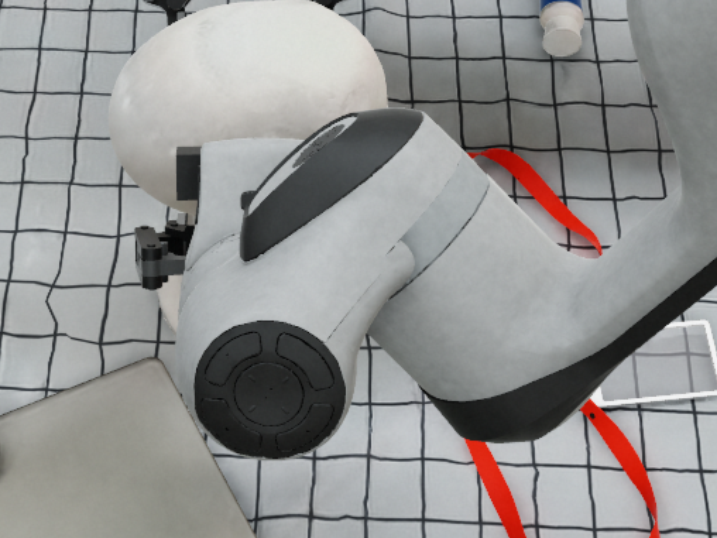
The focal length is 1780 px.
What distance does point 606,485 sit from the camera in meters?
1.223

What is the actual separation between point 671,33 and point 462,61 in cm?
76.8

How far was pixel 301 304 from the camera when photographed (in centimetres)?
79.9

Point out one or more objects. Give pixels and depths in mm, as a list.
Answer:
- red lanyard (496,476): 1218 mm

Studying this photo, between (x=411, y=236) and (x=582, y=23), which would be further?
(x=582, y=23)

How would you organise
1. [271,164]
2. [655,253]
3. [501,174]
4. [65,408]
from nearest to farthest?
[655,253], [271,164], [65,408], [501,174]

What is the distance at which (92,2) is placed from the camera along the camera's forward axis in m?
1.477

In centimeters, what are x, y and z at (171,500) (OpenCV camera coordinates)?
(-12.4, 15.4, 118.2)

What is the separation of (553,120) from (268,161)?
53.2 centimetres

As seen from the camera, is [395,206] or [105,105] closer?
[395,206]

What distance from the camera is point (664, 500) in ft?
3.995

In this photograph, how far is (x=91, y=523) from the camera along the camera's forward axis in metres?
1.169

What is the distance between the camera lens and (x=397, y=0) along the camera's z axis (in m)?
1.488

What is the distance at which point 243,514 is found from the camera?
117.9 cm

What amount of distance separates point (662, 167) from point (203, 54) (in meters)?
0.448

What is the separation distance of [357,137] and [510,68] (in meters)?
0.639

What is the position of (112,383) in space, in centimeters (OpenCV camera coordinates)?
(-17.1, 8.0, 123.5)

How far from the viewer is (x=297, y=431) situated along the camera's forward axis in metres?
0.807
